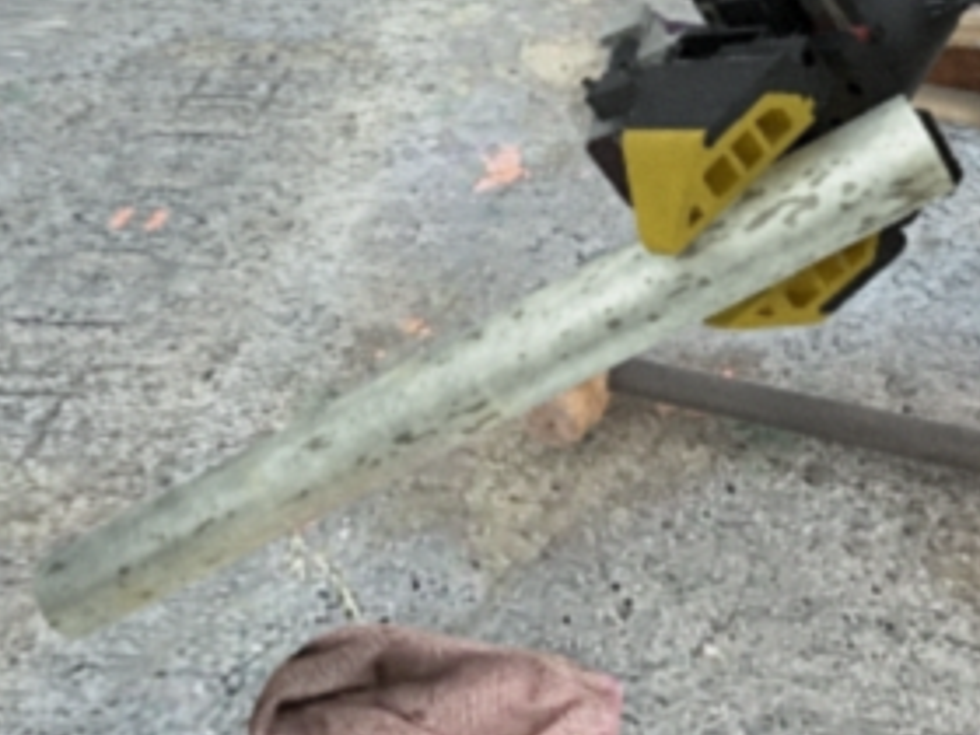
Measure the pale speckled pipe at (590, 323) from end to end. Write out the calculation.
Real size ≈ 34.7 cm
Endpoints: (45, 619), (930, 140)
Size in the image = √((930 − 45)² + (619 − 140)²) = 1006 px
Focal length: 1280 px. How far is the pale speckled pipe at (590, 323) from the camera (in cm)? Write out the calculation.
Depth = focal length × real size / size in the image = 1280 × 34.7 / 1006 = 44.2 cm
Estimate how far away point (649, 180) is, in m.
0.401
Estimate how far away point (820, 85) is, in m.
0.400
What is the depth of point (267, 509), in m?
0.441
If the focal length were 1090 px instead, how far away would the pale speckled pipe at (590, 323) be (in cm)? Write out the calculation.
Depth = focal length × real size / size in the image = 1090 × 34.7 / 1006 = 37.6 cm
